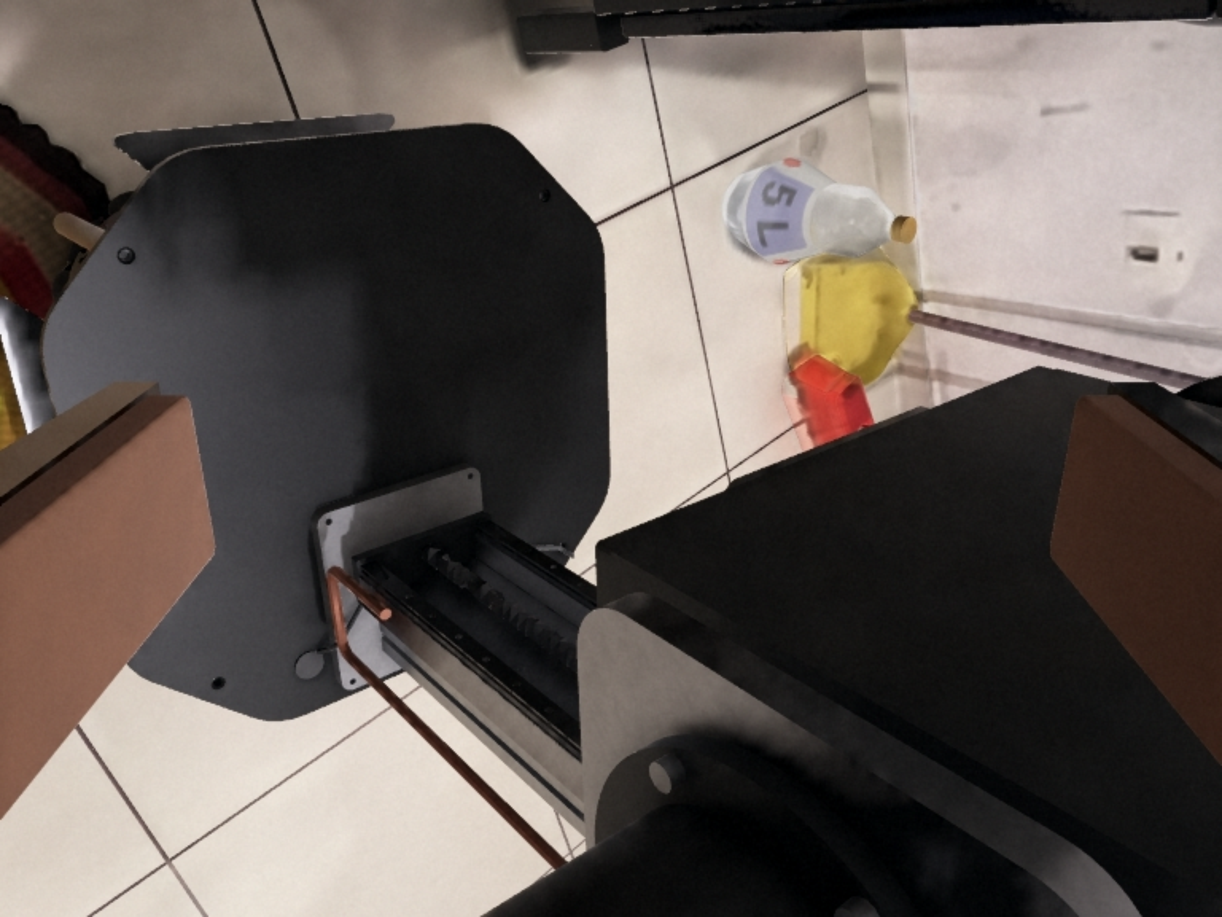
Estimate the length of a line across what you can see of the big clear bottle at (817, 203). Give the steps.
Physical span ~ 13.3 cm
Edge pixels: (814, 165), (822, 253)
Span in pixels = sqrt((822 - 814)**2 + (253 - 165)**2) = 88 px
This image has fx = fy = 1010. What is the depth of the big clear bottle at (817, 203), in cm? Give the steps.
Depth = focal length * physical span / span in pixels = 1010 * 13.3 / 88 = 152.6 cm
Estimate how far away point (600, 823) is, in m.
0.349
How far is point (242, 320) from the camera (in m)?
0.814
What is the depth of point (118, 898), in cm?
124.9
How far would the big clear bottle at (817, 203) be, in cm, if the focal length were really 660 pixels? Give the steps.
Depth = focal length * physical span / span in pixels = 660 * 13.3 / 88 = 99.8 cm
